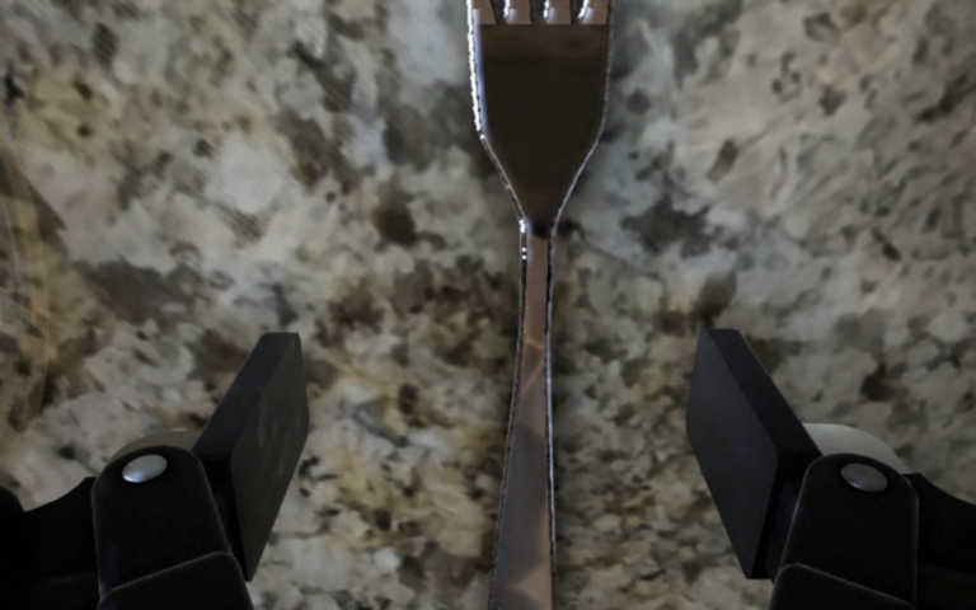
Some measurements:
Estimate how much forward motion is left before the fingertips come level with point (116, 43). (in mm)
Around 10 millimeters.
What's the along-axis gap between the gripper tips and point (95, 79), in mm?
Around 10 millimeters.
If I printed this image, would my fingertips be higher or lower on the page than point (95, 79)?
Lower.
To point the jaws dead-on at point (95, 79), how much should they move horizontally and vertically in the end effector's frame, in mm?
Left by 69 millimeters, up by 50 millimeters.
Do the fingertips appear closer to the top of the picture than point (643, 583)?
Yes.
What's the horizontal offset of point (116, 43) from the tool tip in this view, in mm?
Left by 65 millimeters.
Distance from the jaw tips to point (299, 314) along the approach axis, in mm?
Around 9 millimeters.
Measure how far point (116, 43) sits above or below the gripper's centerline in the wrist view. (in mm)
Up by 55 millimeters.
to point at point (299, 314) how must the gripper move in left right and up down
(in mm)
Left by 39 millimeters, up by 5 millimeters.
